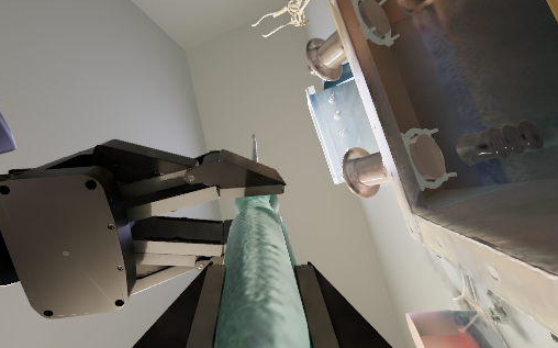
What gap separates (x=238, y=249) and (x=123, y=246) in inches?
2.63

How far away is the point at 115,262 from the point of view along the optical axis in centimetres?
10.4

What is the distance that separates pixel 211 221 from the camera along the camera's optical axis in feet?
0.498

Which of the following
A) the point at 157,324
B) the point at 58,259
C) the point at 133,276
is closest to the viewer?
the point at 157,324

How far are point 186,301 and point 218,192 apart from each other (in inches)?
2.50

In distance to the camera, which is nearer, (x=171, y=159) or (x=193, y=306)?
(x=193, y=306)

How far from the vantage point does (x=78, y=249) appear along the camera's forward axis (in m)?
0.097

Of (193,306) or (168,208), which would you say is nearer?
(193,306)

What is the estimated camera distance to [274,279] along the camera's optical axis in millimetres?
71

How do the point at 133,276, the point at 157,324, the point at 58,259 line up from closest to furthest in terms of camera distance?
1. the point at 157,324
2. the point at 58,259
3. the point at 133,276

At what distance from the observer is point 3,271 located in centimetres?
9.7

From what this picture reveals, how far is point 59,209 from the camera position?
0.088 metres

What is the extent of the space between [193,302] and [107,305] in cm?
8.9

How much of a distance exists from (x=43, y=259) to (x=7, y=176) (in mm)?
103

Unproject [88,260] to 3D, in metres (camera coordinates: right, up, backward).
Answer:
(-0.096, -0.042, -0.100)

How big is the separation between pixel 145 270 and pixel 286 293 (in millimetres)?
110

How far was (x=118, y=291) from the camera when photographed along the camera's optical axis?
11.0cm

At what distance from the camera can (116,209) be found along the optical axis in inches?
3.92

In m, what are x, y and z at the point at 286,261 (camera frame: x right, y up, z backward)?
(0.001, -0.031, -0.082)

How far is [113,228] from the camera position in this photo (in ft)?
0.321

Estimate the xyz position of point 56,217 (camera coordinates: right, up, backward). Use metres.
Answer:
(-0.103, -0.020, -0.089)

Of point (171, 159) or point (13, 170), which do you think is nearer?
point (171, 159)

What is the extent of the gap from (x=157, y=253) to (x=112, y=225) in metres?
0.033
